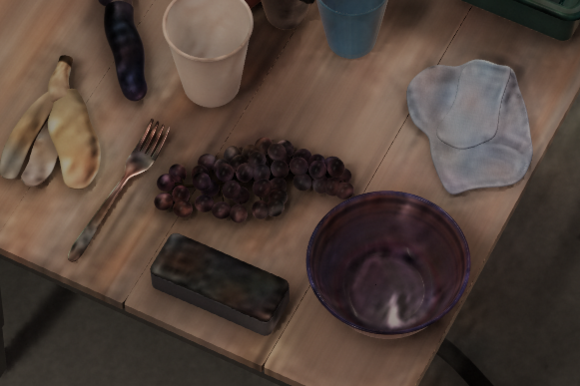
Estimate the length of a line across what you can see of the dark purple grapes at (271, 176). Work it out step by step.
True size: about 19.1 cm
Edge pixels: (154, 205), (340, 159)
Size in the image = sqrt((340 - 154)^2 + (205 - 159)^2) = 192 px
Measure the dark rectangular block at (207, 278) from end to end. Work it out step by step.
True size: about 13.5 cm
Edge pixels: (156, 256), (283, 311)
Size in the image = sqrt((283 - 156)^2 + (311 - 256)^2) = 138 px
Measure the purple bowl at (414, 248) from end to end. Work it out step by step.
True size: about 15.2 cm
Edge pixels: (333, 208), (442, 317)
Size in the image = sqrt((442 - 333)^2 + (317 - 208)^2) = 154 px
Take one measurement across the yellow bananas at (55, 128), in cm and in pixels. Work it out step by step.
True size: about 9.3 cm
Edge pixels: (26, 110), (100, 158)
Size in the image = sqrt((100 - 26)^2 + (158 - 110)^2) = 88 px
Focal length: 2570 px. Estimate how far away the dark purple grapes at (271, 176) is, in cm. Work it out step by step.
Depth = focal length * true size / size in the image = 2570 * 19.1 / 192 = 255.7 cm
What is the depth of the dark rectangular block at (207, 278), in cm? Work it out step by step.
Depth = focal length * true size / size in the image = 2570 * 13.5 / 138 = 251.4 cm
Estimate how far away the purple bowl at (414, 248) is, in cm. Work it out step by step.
Depth = focal length * true size / size in the image = 2570 * 15.2 / 154 = 253.7 cm
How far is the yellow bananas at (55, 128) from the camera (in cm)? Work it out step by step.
Depth = focal length * true size / size in the image = 2570 * 9.3 / 88 = 271.6 cm
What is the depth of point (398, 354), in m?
2.493
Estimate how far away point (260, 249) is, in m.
2.556
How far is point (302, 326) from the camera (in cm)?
251.1
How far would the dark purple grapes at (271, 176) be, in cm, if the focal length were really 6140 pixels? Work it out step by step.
Depth = focal length * true size / size in the image = 6140 * 19.1 / 192 = 610.8 cm
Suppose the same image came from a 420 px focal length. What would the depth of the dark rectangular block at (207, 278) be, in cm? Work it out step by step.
Depth = focal length * true size / size in the image = 420 * 13.5 / 138 = 41.1 cm
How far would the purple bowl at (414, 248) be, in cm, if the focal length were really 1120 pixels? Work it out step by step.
Depth = focal length * true size / size in the image = 1120 * 15.2 / 154 = 110.5 cm
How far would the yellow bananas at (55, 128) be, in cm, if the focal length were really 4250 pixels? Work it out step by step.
Depth = focal length * true size / size in the image = 4250 * 9.3 / 88 = 449.1 cm
